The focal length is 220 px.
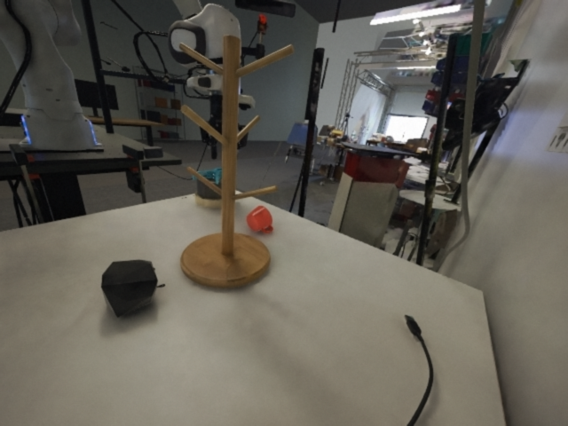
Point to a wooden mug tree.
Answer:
(229, 249)

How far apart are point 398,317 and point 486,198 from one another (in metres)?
0.606

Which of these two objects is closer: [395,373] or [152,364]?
[152,364]

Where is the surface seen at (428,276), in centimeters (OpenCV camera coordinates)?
(29.9, 13.1, 44.7)

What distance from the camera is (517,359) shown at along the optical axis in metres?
0.260

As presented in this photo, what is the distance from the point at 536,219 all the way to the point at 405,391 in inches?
13.53

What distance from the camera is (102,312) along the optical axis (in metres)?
0.283

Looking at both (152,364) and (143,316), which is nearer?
(152,364)

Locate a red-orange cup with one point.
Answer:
(261, 213)

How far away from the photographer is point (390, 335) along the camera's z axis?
1.003 feet

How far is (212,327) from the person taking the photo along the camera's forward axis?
282mm

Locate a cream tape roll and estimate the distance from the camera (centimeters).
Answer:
(217, 201), 62.3 centimeters

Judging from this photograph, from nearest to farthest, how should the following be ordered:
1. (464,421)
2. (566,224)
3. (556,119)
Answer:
(464,421), (566,224), (556,119)

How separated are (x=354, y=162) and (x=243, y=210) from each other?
70.7 centimetres

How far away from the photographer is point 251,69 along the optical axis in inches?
11.11

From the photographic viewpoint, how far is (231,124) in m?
0.314

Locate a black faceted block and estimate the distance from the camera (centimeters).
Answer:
[141, 279], 28.1 centimeters

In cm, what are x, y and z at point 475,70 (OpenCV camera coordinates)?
(14.2, -10.6, 16.0)

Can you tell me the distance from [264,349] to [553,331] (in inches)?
12.27

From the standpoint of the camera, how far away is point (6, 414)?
18.5 cm

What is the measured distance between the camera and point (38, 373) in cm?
21.5
